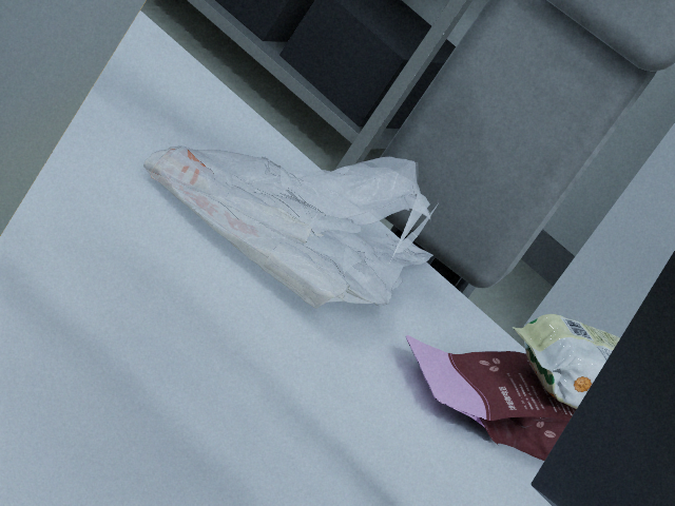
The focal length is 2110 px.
Query: Let me know the depth of the white plastic bag at (x=321, y=261).
Result: 1.65 m
Query: Of the spot at pixel (x=53, y=494) and the spot at pixel (x=463, y=426), which lies nearer to the camera?
Result: the spot at pixel (x=53, y=494)
Query: Depth reading at the spot at pixel (x=62, y=425)?
Result: 1.29 m
Query: From the camera's point of view, which is nearer: the spot at pixel (x=225, y=135) or the spot at pixel (x=38, y=141)?
Result: the spot at pixel (x=38, y=141)
Query: So how far away from us is the spot at pixel (x=121, y=471) in this picture?
Result: 1.29 m
Query: What's the distance from my viewpoint to the spot at pixel (x=190, y=299)?
Result: 1.55 m
